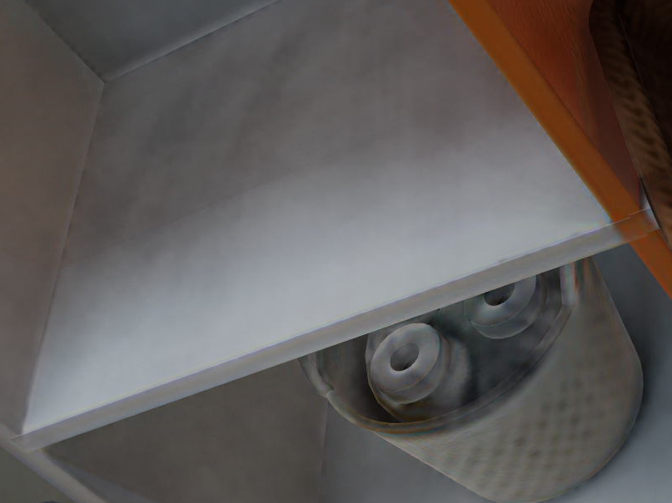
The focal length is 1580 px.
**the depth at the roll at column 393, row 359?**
103.8 centimeters

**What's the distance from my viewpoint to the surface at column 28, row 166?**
101.8 centimeters

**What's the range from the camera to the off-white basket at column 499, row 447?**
99.7 centimeters

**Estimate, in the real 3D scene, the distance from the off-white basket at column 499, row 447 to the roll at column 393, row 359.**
9.3 centimeters

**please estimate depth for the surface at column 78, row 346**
94.6 centimeters

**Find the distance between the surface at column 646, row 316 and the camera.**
111.6 centimeters

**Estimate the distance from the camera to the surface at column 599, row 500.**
104.3 centimeters

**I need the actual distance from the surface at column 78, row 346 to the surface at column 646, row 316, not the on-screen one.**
41.0 centimeters

